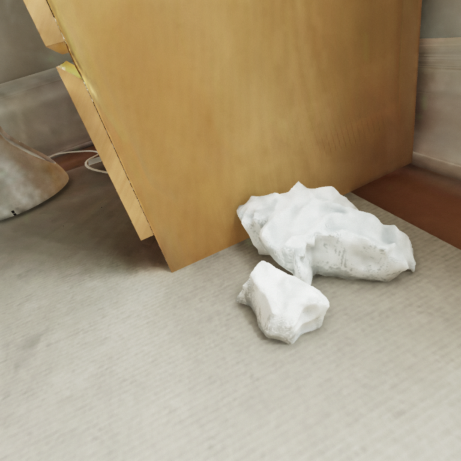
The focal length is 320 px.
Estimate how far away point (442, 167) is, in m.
0.525
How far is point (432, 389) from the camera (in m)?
0.263
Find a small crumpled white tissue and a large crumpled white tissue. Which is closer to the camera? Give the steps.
Small crumpled white tissue: at (268, 290), depth ≈ 31.4 cm
Large crumpled white tissue: at (318, 217), depth ≈ 35.4 cm
Depths: 31.4 < 35.4
Answer: small crumpled white tissue
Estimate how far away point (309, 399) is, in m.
0.277
